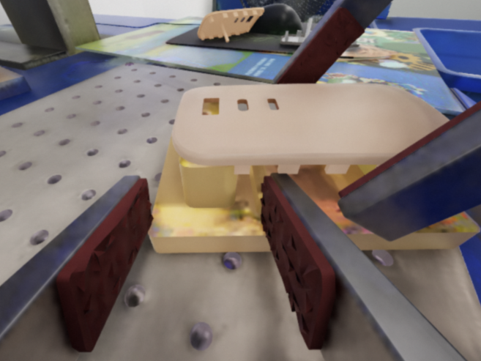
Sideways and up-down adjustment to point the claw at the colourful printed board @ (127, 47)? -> Shift 11.3 cm to the left and 8.9 cm up.
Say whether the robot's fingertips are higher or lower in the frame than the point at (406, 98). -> In the frame, the robot's fingertips appear lower than the point at (406, 98).
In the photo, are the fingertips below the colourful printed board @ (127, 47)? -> Yes.
